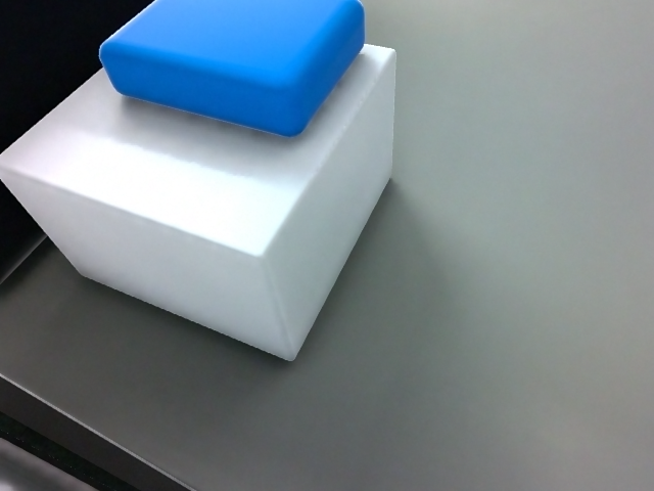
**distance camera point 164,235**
It's roughly 15.3 cm from the lens.

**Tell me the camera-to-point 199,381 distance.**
It's about 19.2 cm away.

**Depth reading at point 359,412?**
The camera is 18.0 cm from point 359,412.

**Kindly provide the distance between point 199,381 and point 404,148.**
Somewhere around 15.4 cm.

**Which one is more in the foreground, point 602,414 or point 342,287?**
I'd say point 602,414.

